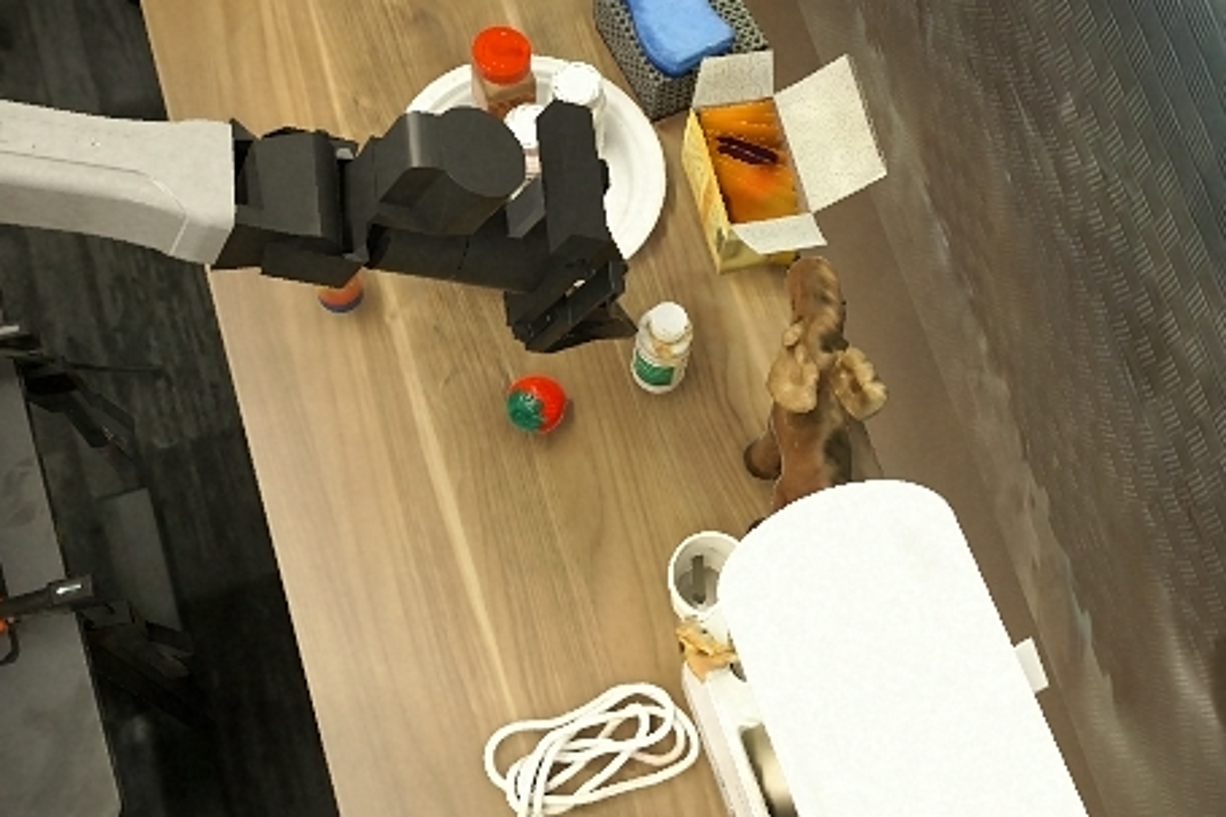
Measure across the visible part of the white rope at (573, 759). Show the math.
Physical size ~ 13.1 cm
Edge pixels: (506, 798), (673, 703)
Size in pixels = sqrt((673 - 506)**2 + (798 - 703)**2) = 192 px
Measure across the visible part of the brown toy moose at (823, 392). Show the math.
Physical size ~ 8.2 cm
Edge pixels: (768, 379), (883, 406)
Size in pixels = sqrt((883 - 768)**2 + (406 - 379)**2) = 118 px
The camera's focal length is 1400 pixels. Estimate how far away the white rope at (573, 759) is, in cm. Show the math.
Depth = focal length * physical size / size in pixels = 1400 * 13.1 / 192 = 95.5 cm
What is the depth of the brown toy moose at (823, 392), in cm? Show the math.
Depth = focal length * physical size / size in pixels = 1400 * 8.2 / 118 = 97.3 cm
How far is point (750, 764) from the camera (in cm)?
86.7
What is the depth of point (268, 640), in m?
2.005
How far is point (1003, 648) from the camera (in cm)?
74.2
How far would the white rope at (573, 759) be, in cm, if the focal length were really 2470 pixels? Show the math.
Depth = focal length * physical size / size in pixels = 2470 * 13.1 / 192 = 168.5 cm
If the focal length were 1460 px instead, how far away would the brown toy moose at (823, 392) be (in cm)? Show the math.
Depth = focal length * physical size / size in pixels = 1460 * 8.2 / 118 = 101.5 cm
